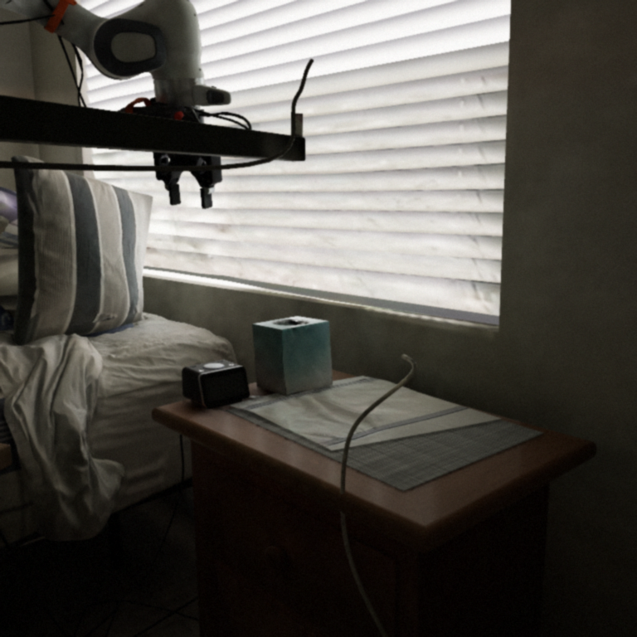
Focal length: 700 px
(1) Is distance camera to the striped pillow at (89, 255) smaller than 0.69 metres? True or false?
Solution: false
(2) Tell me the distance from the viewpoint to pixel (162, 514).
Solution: about 2.25 metres
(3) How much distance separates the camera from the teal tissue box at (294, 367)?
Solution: about 1.34 metres
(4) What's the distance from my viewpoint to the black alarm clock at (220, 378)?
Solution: about 1.28 metres
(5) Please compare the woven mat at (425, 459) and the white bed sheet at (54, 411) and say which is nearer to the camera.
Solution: the woven mat
